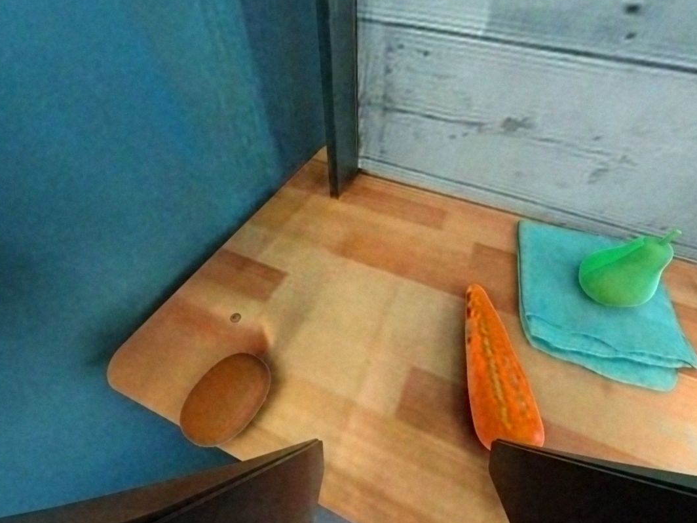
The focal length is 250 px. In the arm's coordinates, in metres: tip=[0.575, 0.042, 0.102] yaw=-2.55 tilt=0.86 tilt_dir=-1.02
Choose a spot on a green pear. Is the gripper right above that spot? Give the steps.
Green pear: pixel (614, 280)
Spot straight below the gripper: (389, 452)
Offset right in the image ≈ 0.140 m
Offset up in the image ≈ 0.085 m
Image right, in the arm's axes = (cos(yaw), sin(yaw)) = (cos(-2.55), sin(-2.55)) = (-0.830, -0.558)
Image up, in the arm's axes = (-sin(yaw), cos(yaw)) = (0.558, -0.830)
Move = offset right × image right + offset up × image up = 0.140 × (-0.830, -0.558) + 0.085 × (0.558, -0.830) = (-0.069, -0.149) m
Goal = tip + move = (0.575, 0.042) + (-0.069, -0.149) = (0.506, -0.107) m
Length of the move = √((-0.069)² + (-0.149)²) = 0.164 m
Lined up (within 0.02 m)? 0.164 ≥ 0.02, so no
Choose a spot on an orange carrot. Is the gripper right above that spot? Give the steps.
Orange carrot: pixel (505, 416)
Spot straight below the gripper: (389, 452)
Offset right in the image ≈ 0.051 m
Offset up in the image ≈ 0.013 m
Image right, in the arm's axes = (cos(yaw), sin(yaw)) = (cos(-2.55), sin(-2.55)) = (-0.830, -0.558)
Image up, in the arm's axes = (-sin(yaw), cos(yaw)) = (0.558, -0.830)
Move = offset right × image right + offset up × image up = 0.051 × (-0.830, -0.558) + 0.013 × (0.558, -0.830) = (-0.035, -0.039) m
Goal = tip + move = (0.575, 0.042) + (-0.035, -0.039) = (0.540, 0.003) m
Length of the move = √((-0.035)² + (-0.039)²) = 0.052 m
Lined up (within 0.02 m)? 0.052 ≥ 0.02, so no
